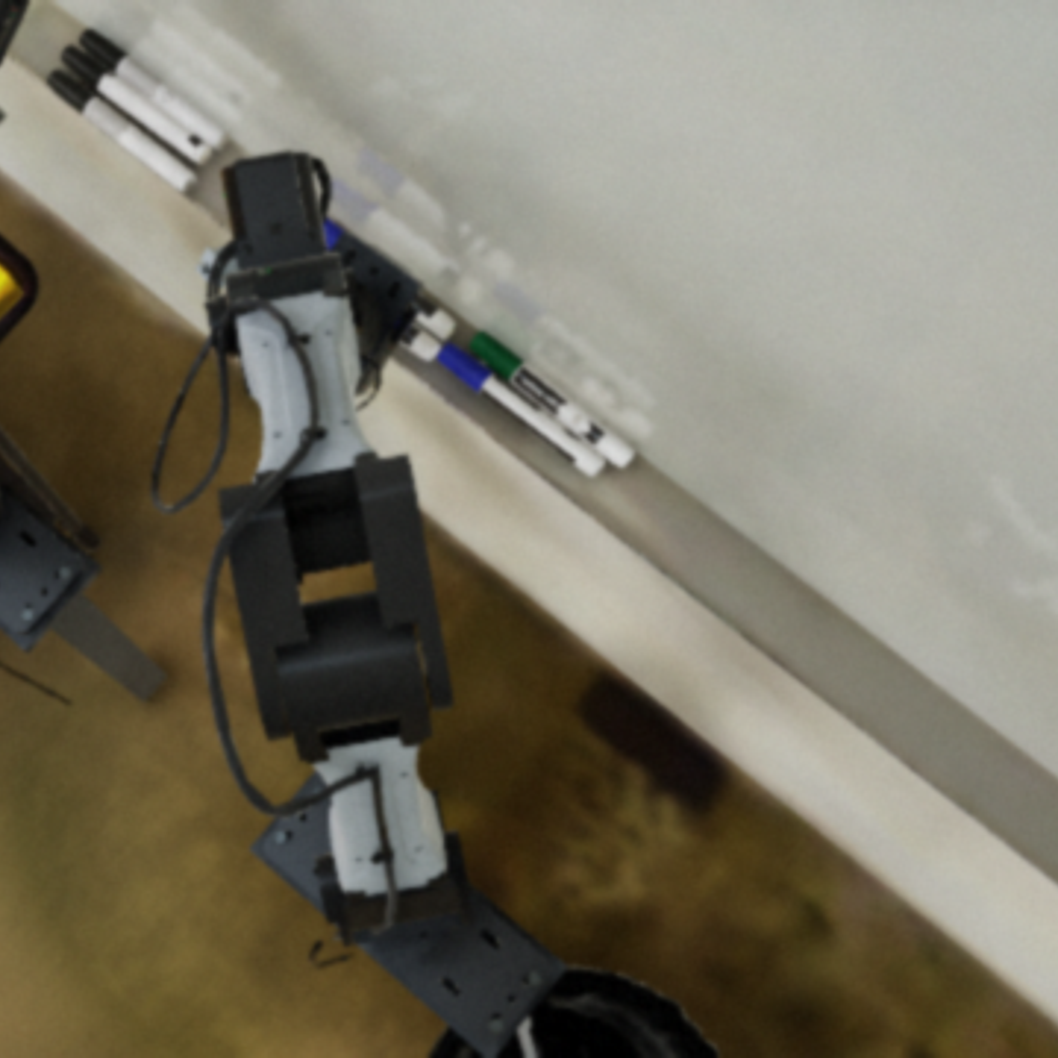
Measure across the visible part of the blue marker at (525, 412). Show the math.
Real size ≈ 10.0 cm
Opposite edges: (485, 382), (599, 469)
Apparent size = √((599 − 485)² + (469 − 382)²) = 143 px
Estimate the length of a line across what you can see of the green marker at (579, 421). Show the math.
Real size ≈ 10.1 cm
Opposite edges: (515, 370), (628, 460)
Apparent size = √((628 − 515)² + (460 − 370)²) = 144 px
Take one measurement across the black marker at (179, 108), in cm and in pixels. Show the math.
Real size ≈ 10.2 cm
Opposite edges: (120, 63), (225, 143)
Apparent size = √((225 − 120)² + (143 − 63)²) = 132 px
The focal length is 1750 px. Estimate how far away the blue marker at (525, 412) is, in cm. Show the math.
Depth = focal length × real size ÷ apparent size = 1750 × 10.0 ÷ 143 = 122.4 cm
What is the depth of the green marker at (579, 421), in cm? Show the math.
Depth = focal length × real size ÷ apparent size = 1750 × 10.1 ÷ 144 = 122.7 cm
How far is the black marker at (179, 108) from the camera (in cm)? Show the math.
Depth = focal length × real size ÷ apparent size = 1750 × 10.2 ÷ 132 = 135.2 cm
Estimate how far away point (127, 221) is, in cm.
191.5
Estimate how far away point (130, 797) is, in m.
2.008
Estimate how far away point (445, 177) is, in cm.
105.9
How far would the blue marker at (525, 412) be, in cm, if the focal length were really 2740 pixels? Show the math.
Depth = focal length × real size ÷ apparent size = 2740 × 10.0 ÷ 143 = 191.6 cm
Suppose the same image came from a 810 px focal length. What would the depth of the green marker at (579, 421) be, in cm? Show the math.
Depth = focal length × real size ÷ apparent size = 810 × 10.1 ÷ 144 = 56.8 cm
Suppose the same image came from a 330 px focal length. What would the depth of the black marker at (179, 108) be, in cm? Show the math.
Depth = focal length × real size ÷ apparent size = 330 × 10.2 ÷ 132 = 25.5 cm
